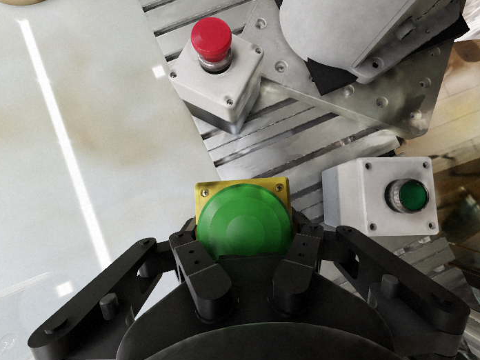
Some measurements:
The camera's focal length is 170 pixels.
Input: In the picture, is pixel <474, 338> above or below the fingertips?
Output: below
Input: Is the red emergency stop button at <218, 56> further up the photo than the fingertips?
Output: yes
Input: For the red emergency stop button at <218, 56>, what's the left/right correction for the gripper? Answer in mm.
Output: left 21mm
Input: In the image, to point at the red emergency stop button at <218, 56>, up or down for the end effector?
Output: up
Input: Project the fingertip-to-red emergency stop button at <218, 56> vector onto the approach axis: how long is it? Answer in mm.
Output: ~17mm
